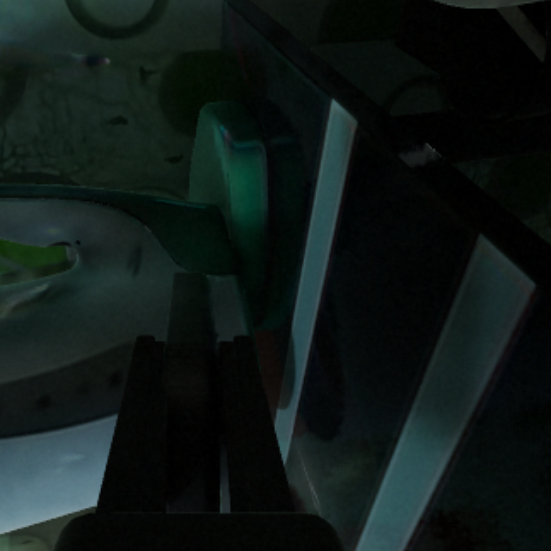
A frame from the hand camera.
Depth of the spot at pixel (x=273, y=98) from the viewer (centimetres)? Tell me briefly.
Depth: 29.2 centimeters.
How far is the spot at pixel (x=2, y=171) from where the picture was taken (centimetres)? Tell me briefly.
36.4 centimeters, roughly.
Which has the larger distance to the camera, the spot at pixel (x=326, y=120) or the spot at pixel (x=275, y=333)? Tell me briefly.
the spot at pixel (x=275, y=333)
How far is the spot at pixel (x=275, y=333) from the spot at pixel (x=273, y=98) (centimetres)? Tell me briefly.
13.9 centimeters or so.
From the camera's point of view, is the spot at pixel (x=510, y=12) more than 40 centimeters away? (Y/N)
N
